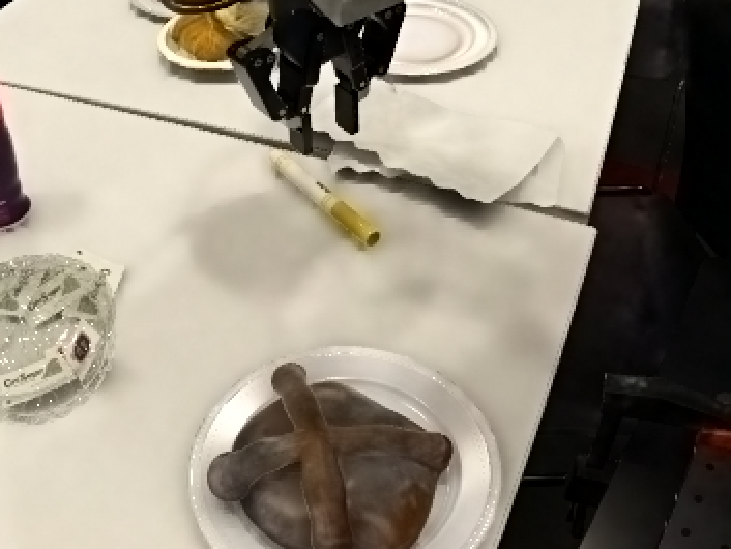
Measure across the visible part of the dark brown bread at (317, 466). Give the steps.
True span ~ 12.4 cm
Opposite edges: (242, 428), (426, 523)
Span in pixels = sqrt((426 - 242)**2 + (523 - 428)**2) = 207 px
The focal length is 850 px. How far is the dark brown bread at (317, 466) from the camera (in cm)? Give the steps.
Distance from the camera = focal length * true span / span in pixels = 850 * 12.4 / 207 = 50.9 cm
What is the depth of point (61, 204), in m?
0.70
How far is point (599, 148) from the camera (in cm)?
75.2
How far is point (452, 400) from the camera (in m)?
0.54
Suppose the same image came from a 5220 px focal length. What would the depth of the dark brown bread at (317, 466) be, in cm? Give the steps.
Distance from the camera = focal length * true span / span in pixels = 5220 * 12.4 / 207 = 312.7 cm
